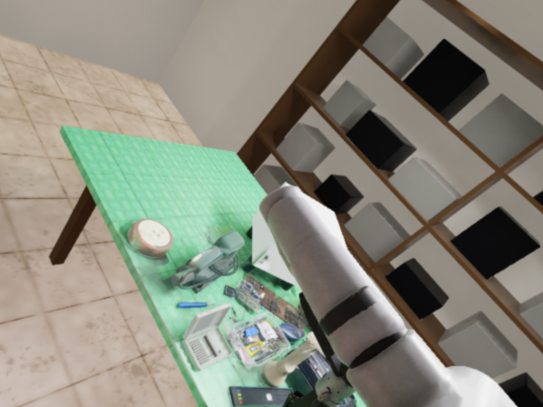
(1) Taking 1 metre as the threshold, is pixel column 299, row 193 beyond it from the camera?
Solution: No
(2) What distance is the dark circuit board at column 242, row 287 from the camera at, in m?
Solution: The depth is 1.103 metres.
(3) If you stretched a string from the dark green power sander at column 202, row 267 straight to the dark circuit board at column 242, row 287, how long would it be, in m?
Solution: Close to 0.252 metres.
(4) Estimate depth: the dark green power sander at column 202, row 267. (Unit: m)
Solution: 0.888 metres.
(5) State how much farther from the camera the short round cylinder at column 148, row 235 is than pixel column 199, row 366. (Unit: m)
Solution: The short round cylinder at column 148, row 235 sits 0.140 metres further back.
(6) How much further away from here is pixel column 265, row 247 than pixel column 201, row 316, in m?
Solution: About 0.323 metres further away.
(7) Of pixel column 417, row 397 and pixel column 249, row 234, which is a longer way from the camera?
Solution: Looks like pixel column 249, row 234.
